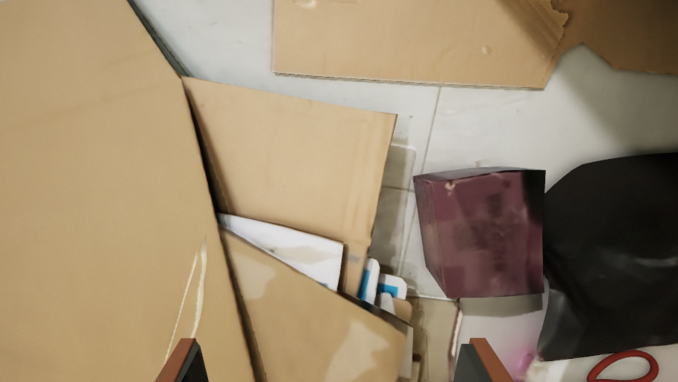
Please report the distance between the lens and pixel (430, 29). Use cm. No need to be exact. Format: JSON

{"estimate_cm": 36}

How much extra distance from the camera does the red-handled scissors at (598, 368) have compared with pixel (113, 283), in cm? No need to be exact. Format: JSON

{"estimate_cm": 15}

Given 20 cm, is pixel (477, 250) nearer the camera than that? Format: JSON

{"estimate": false}

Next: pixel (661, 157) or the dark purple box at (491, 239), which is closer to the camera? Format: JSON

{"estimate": "dark purple box at (491, 239)"}

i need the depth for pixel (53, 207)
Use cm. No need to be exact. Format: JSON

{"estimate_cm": 32}

